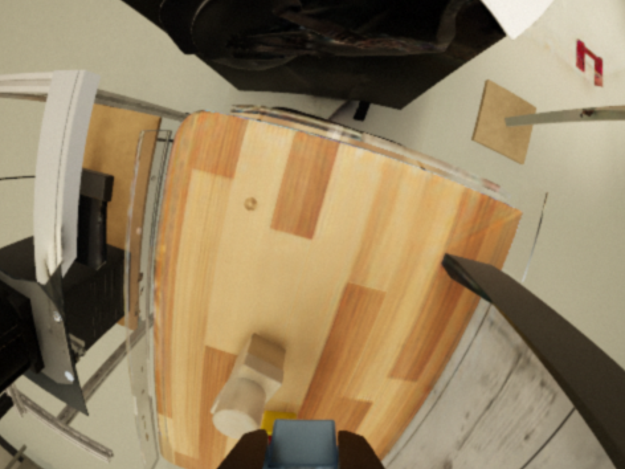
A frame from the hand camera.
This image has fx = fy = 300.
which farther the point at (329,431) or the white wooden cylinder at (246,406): The white wooden cylinder at (246,406).
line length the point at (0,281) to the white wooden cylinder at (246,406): 0.285 meters.
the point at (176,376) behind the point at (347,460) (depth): 0.141 meters.
